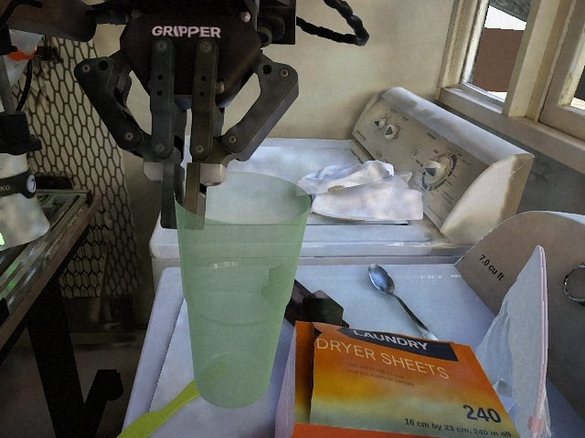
Question: Estimate the camera's range to the tumbler at pixel (228,281). Measure in mm. Just the number.
Answer: 229

Question: What's the depth of the spot at (572,377) in this frame in mm? Just the number.
Answer: 512

Question: Give me the difference in range between the white cloth at pixel (332,183) and the yellow green utensil at pixel (143,429), the first being farther. Measure in mm. Just the number.
Answer: 473

Question: distance from camera to the metal spoon at pixel (381,284) in mm? Just the number.
Answer: 689

Question: Give me the range from the camera to the spot at (54,297). Measure in mm. Just the number.
Answer: 1011

